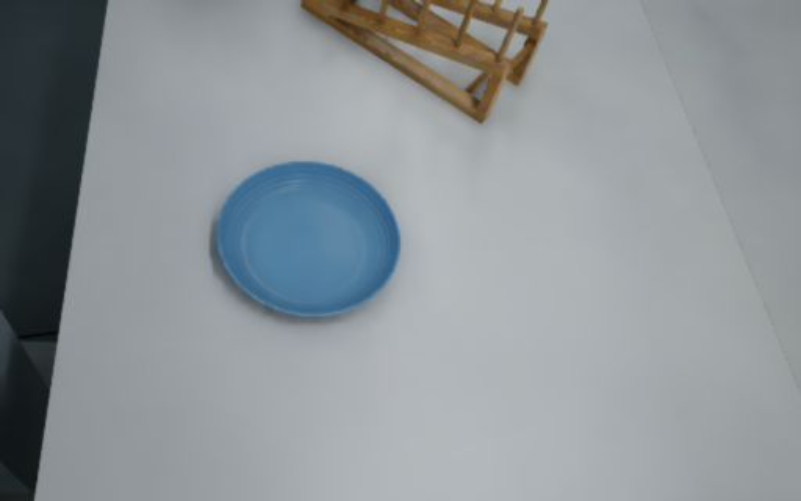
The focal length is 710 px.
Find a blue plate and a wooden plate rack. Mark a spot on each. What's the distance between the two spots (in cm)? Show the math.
Blue plate: pixel (335, 245), depth ≈ 79.8 cm
Wooden plate rack: pixel (457, 41), depth ≈ 88.7 cm
Offset in the image plane ≈ 29.1 cm
Depth offset = 88.7 - 79.8 = 8.9 cm
Total distance = √(offset in the image plane² + depth offset²) = √(29.1² + 8.9²) = 30.4 cm
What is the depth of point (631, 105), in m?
1.022
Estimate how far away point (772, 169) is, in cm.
100.9
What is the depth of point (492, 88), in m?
0.895
